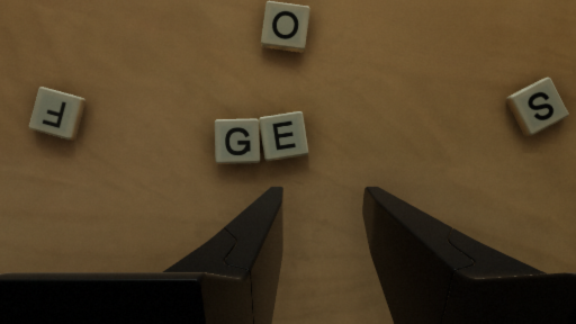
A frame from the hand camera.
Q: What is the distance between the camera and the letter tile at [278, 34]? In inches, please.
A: ~5.6 in
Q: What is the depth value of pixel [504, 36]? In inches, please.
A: ~5.7 in
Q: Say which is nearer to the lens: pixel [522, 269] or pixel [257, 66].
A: pixel [522, 269]
